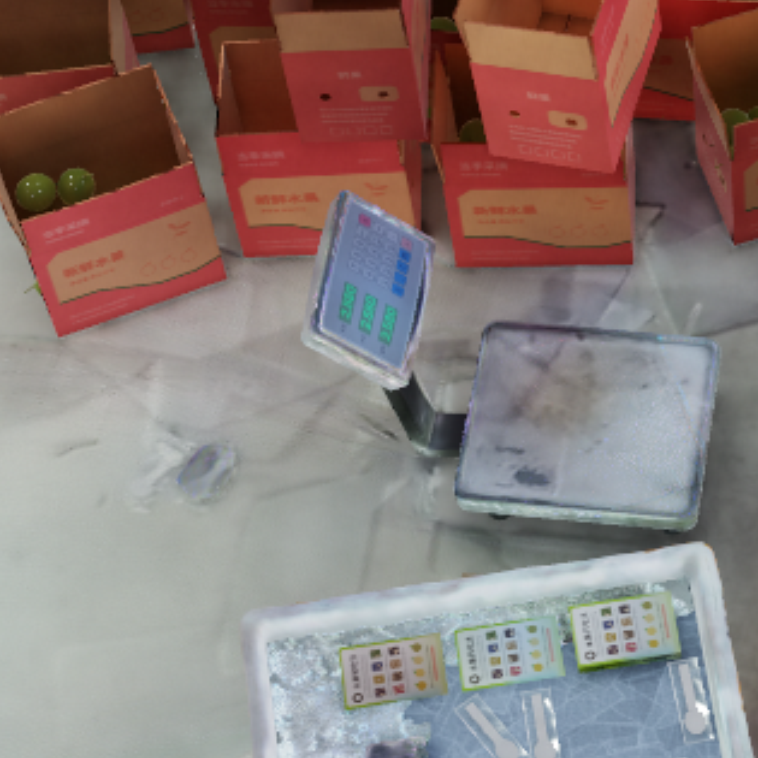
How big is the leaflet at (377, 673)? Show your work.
Real span ≈ 12.8 cm
Edge pixels: (341, 679), (444, 663)
Apparent span = √((444 − 341)² + (679 − 663)²) = 104 px
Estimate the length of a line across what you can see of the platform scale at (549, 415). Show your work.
Real span ≈ 59.3 cm
Edge pixels: (305, 309), (704, 472)
Apparent span = √((704 − 305)² + (472 − 309)²) = 431 px
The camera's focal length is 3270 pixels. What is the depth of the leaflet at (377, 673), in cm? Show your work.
Distance = focal length × real span / apparent span = 3270 × 12.8 / 104 = 402.5 cm
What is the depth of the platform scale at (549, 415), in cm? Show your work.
Distance = focal length × real span / apparent span = 3270 × 59.3 / 431 = 449.9 cm
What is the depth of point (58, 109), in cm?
451.4
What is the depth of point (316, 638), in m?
4.066
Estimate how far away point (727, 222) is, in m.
4.666
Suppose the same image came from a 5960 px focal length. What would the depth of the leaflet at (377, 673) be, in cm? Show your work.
Distance = focal length × real span / apparent span = 5960 × 12.8 / 104 = 733.5 cm
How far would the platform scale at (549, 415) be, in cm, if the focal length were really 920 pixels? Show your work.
Distance = focal length × real span / apparent span = 920 × 59.3 / 431 = 126.6 cm
